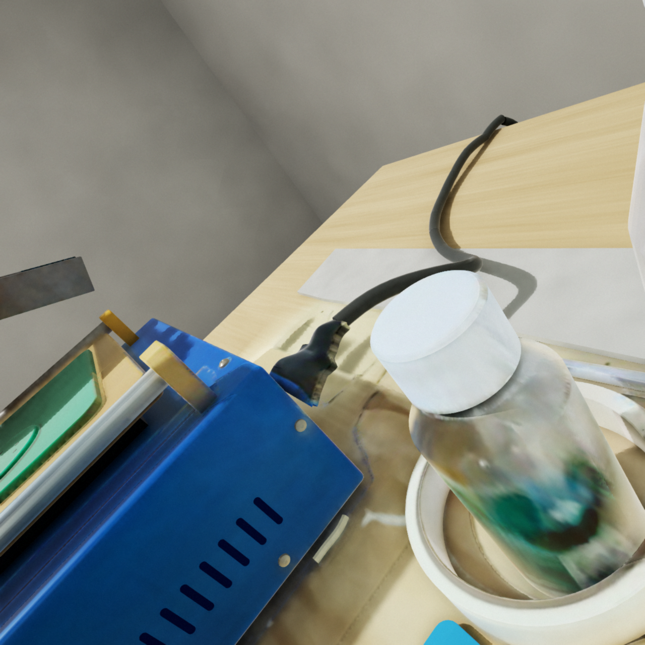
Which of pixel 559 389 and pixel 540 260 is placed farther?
pixel 540 260

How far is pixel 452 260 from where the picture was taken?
347 millimetres

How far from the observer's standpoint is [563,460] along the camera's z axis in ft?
0.395

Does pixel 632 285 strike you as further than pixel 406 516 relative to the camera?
Yes

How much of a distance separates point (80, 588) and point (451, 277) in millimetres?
177

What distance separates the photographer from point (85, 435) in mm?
193

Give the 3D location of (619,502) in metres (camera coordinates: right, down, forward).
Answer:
(0.085, 0.052, 0.136)

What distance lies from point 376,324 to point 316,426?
106 mm

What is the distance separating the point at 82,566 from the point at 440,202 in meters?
0.401

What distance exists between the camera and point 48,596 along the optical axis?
17.4 centimetres

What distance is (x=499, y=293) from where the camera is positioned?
300 mm

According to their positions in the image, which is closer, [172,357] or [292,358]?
[172,357]

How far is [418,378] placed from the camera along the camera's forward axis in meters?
0.116

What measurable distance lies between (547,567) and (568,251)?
8.05 inches

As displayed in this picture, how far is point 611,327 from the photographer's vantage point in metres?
0.226

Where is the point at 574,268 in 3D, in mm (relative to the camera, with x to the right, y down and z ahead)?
(146, -31, 274)

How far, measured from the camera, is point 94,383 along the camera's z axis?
247 millimetres
